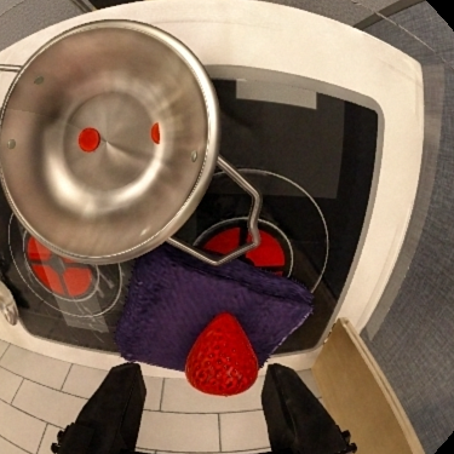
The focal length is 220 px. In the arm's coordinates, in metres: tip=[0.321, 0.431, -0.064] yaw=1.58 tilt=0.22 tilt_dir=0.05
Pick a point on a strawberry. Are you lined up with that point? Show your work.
Strawberry: pixel (234, 355)
Where the gripper would land: (202, 351)
Offset right in the image ≈ 0.015 m
Offset up in the image ≈ 0.002 m
Image right, in the arm's axes = (cos(yaw), sin(yaw)) = (cos(1.58), sin(1.58)) = (-0.009, 1.000)
Image up, in the arm's axes = (-sin(yaw), cos(yaw)) = (-1.000, -0.009)
Move = offset right × image right + offset up × image up = 0.015 × (-0.009, 1.000) + 0.002 × (-1.000, -0.009) = (-0.002, 0.015) m
Target = tip + move = (0.321, 0.431) + (-0.002, 0.015) = (0.319, 0.446) m
Length of the move = √((-0.002)² + 0.015²) = 0.015 m
Lined up (within 0.02 m)? 0.015 < 0.02, so yes
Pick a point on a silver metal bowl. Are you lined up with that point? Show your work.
Silver metal bowl: pixel (98, 211)
Where the gripper would land: (202, 351)
Offset right in the image ≈ -0.050 m
Offset up in the image ≈ 0.063 m
Image right, in the arm's axes = (cos(yaw), sin(yaw)) = (cos(1.58), sin(1.58)) = (-0.009, 1.000)
Image up, in the arm's axes = (-sin(yaw), cos(yaw)) = (-1.000, -0.009)
Move = offset right × image right + offset up × image up = -0.050 × (-0.009, 1.000) + 0.063 × (-1.000, -0.009) = (-0.063, -0.051) m
Target = tip + move = (0.321, 0.431) + (-0.063, -0.051) = (0.258, 0.380) m
Length of the move = √((-0.063)² + (-0.051)²) = 0.081 m
Lined up (within 0.02 m)? 0.081 ≥ 0.02, so no
